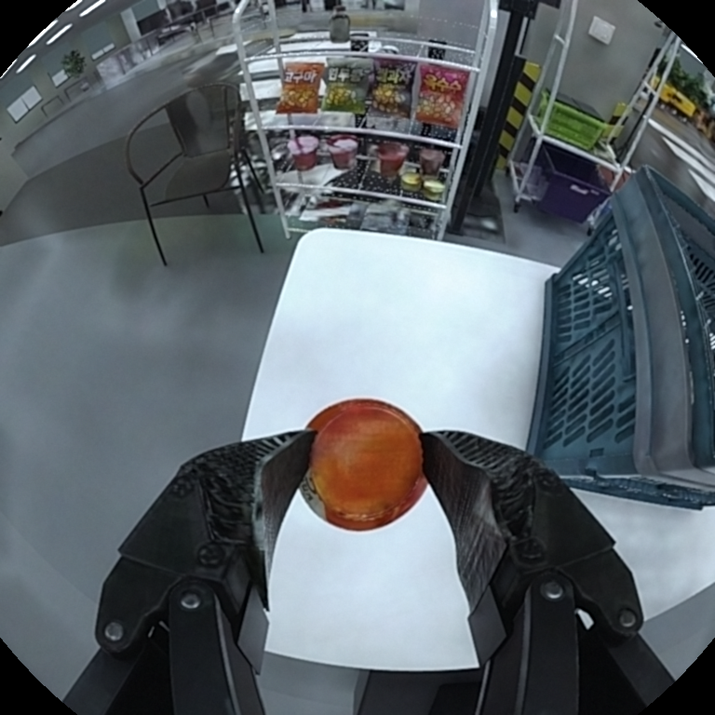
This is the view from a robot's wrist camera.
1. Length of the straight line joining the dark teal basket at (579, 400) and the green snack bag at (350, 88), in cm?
around 111 centimeters
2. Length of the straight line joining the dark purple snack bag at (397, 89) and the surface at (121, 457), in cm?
around 182 centimeters
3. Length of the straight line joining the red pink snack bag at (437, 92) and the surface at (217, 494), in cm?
around 116 centimeters
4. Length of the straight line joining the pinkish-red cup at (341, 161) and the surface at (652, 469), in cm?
around 128 centimeters
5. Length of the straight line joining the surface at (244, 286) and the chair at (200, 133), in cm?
around 88 centimeters
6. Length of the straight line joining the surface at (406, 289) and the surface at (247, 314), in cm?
around 104 centimeters
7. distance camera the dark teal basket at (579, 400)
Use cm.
around 35 centimeters
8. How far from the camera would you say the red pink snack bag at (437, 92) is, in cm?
around 74 centimeters
